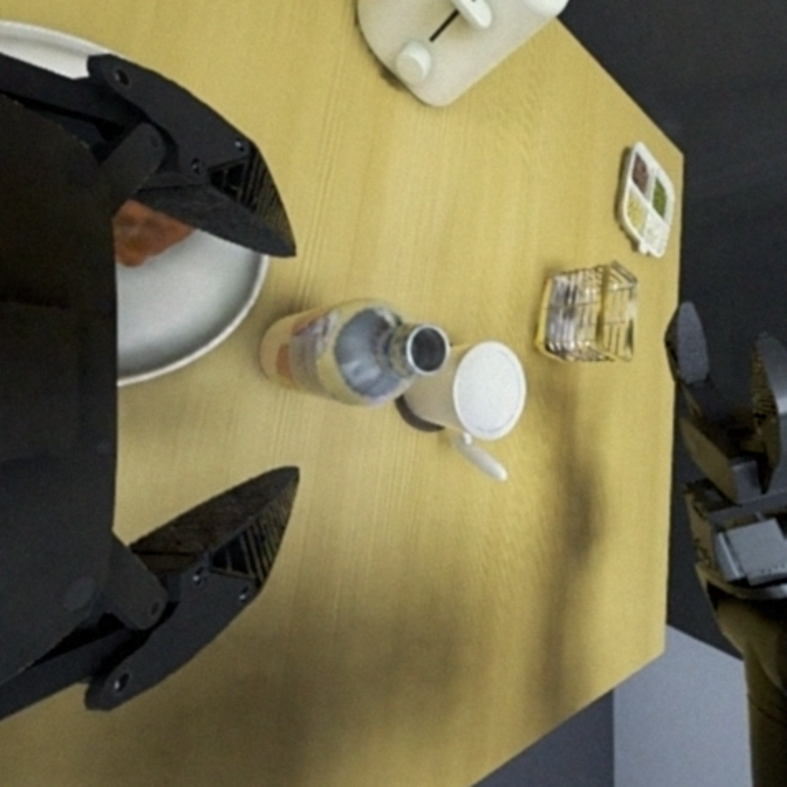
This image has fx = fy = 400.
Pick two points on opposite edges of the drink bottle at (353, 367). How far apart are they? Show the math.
Actual size: about 6.1 cm
Edge pixels: (353, 298), (353, 407)
Size in the image = 407 - 298 = 109 px
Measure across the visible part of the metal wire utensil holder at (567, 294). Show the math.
Actual size: about 12.3 cm
Edge pixels: (538, 307), (635, 315)
Size in the image = sqrt((635 - 538)^2 + (315 - 307)^2) = 97 px
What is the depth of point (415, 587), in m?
0.402
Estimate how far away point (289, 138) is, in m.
0.342
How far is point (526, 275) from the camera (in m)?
0.529
